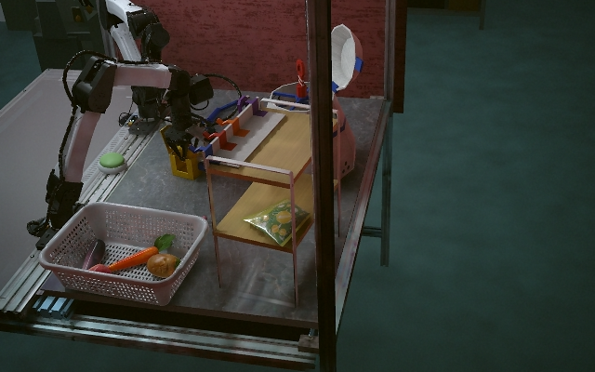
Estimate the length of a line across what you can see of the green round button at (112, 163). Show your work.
Physical size ≈ 8.7 cm
Edges: (97, 163), (127, 163)
Size in pixels = 127 - 97 = 30 px
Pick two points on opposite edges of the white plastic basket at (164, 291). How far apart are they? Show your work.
Physical size ≈ 34.7 cm
Edges: (53, 237), (194, 263)
Size in pixels = √((194 - 53)² + (263 - 237)²) = 143 px
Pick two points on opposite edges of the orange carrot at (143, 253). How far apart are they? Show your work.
Physical size ≈ 16.3 cm
Edges: (116, 270), (174, 236)
Size in pixels = √((174 - 116)² + (270 - 236)²) = 67 px
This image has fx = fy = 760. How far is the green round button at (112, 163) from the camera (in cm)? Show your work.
Distance from the camera = focal length × physical size / size in pixels = 760 × 8.7 / 30 = 220.4 cm
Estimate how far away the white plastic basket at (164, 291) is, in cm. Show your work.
Distance from the camera = focal length × physical size / size in pixels = 760 × 34.7 / 143 = 184.4 cm
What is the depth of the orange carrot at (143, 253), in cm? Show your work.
Distance from the camera = focal length × physical size / size in pixels = 760 × 16.3 / 67 = 184.9 cm
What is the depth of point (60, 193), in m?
1.952
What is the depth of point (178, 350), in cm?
175.3
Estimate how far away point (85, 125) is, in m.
1.930
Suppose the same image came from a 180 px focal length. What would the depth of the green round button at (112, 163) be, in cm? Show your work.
Distance from the camera = focal length × physical size / size in pixels = 180 × 8.7 / 30 = 52.2 cm
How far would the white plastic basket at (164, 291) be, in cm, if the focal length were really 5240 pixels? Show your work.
Distance from the camera = focal length × physical size / size in pixels = 5240 × 34.7 / 143 = 1271.5 cm
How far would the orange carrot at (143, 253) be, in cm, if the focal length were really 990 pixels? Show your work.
Distance from the camera = focal length × physical size / size in pixels = 990 × 16.3 / 67 = 240.9 cm
